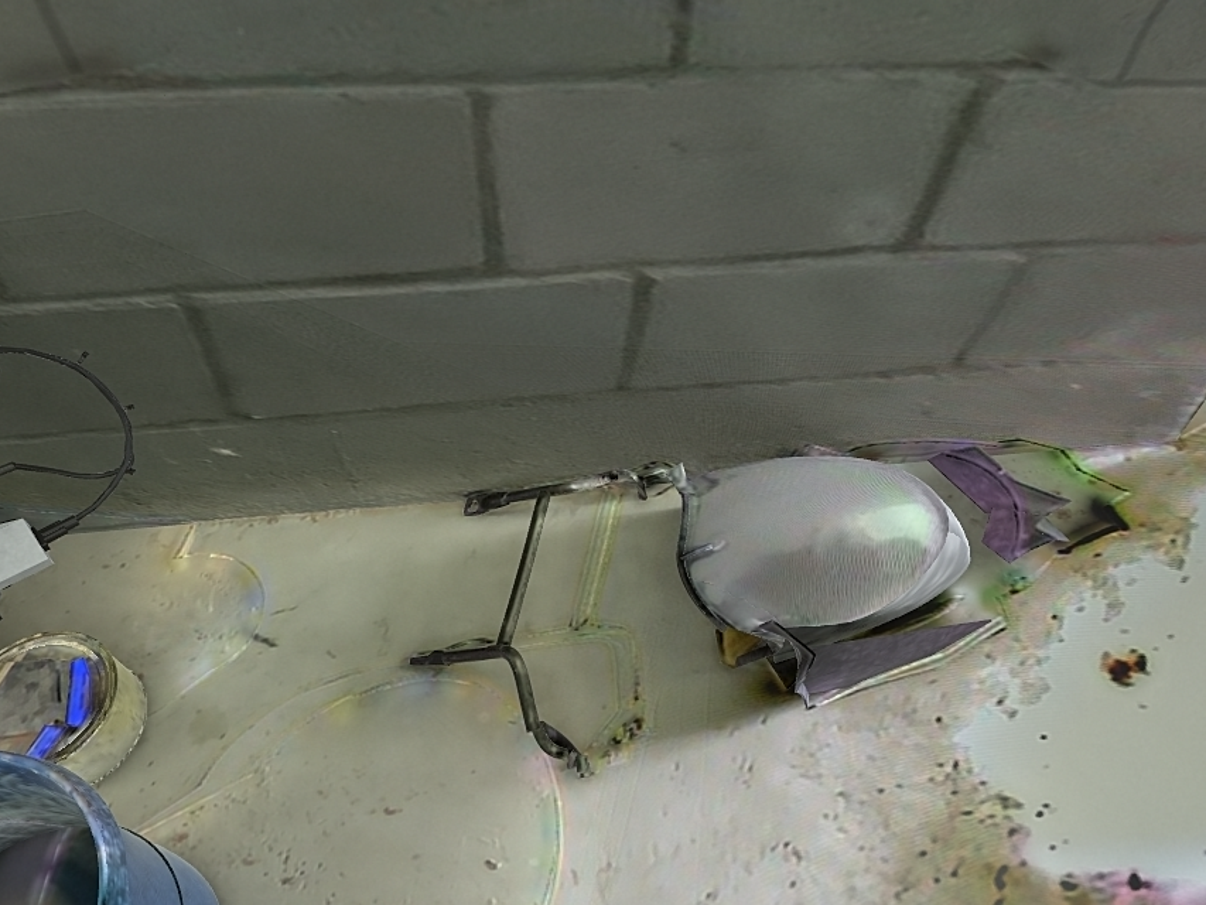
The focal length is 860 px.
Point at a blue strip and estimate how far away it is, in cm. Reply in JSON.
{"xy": [82, 704], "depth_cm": 88.7}
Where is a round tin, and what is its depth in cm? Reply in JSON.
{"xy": [88, 762], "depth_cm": 90.2}
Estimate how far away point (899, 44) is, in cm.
70.6
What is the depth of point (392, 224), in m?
0.778
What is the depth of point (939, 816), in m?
0.983
